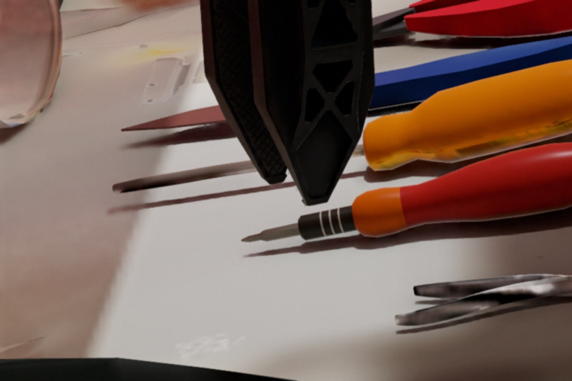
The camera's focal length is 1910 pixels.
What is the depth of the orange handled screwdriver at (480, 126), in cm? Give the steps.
Real size: about 2.8 cm
Edge pixels: (469, 83), (487, 154)
Size in pixels = sqrt((487 - 469)^2 + (154 - 83)^2) = 73 px
Depth = focal length * real size / size in pixels = 1910 * 2.8 / 73 = 73.3 cm
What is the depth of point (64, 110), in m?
0.854
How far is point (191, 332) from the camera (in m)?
0.635
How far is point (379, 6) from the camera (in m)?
0.900
